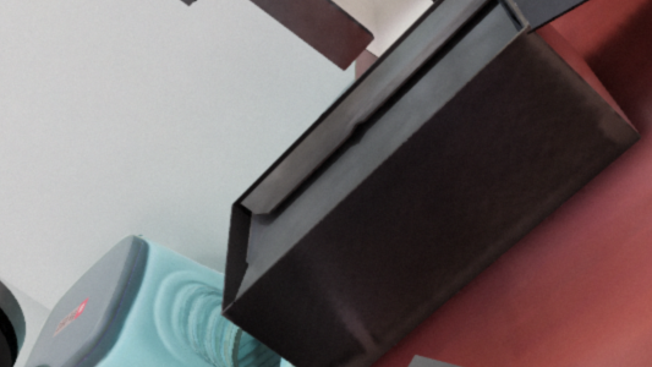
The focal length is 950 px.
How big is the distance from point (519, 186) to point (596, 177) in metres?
0.032

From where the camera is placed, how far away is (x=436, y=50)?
16.83 inches

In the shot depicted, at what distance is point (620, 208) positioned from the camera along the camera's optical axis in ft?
1.218

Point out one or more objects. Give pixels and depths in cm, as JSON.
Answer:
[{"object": "black cardboard box", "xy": [456, 175], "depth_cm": 39.3}]

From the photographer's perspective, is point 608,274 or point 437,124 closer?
point 608,274

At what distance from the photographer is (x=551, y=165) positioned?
1.288 feet

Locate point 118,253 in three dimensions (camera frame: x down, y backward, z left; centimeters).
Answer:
(12.0, -161.4, 35.5)

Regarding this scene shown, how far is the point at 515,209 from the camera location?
402 mm

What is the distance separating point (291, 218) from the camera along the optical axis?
1.428 ft

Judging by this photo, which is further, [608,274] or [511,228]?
[511,228]

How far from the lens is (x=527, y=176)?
0.395m

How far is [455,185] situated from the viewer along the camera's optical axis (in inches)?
15.56

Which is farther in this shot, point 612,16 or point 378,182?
point 612,16

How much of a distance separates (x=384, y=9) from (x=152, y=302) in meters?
0.896

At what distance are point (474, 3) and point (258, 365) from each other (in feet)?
5.042

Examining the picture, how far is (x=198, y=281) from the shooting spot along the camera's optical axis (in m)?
1.635

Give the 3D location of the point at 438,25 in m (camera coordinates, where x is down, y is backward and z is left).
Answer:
(-0.074, -0.444, -0.052)

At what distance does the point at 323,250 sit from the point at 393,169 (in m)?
0.048
